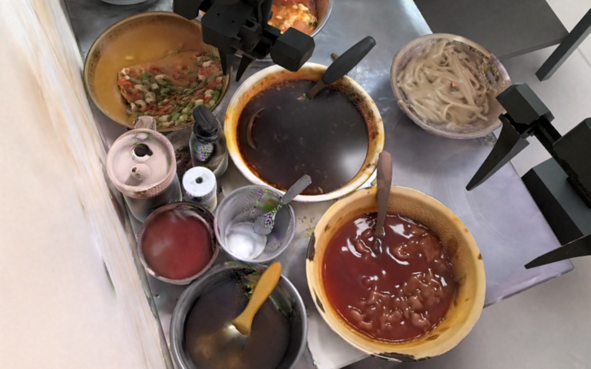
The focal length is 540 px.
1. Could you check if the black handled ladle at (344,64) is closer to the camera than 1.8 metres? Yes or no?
Yes.
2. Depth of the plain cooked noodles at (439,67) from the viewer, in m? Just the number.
0.840
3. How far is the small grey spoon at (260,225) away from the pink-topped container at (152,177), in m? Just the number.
0.170
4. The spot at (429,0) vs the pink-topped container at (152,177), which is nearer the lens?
pink-topped container at (152,177)
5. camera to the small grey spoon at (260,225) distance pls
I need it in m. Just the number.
0.749
